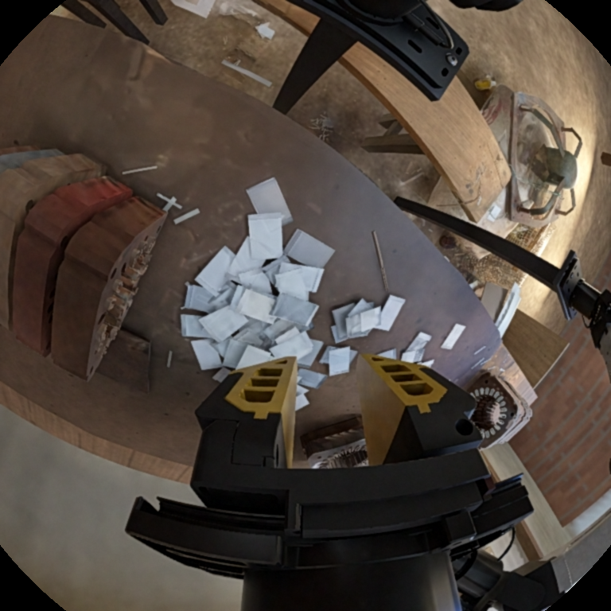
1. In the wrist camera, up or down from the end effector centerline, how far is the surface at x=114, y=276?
1.9 in up
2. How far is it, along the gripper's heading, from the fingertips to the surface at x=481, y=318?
7.6 in
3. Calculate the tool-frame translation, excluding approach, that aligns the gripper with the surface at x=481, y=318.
10.1 in right, 3.3 in down
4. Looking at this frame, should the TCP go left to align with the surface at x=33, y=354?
Yes
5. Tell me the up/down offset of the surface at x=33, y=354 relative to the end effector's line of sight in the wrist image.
2.7 in down
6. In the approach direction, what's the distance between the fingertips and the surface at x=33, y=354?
2.5 in
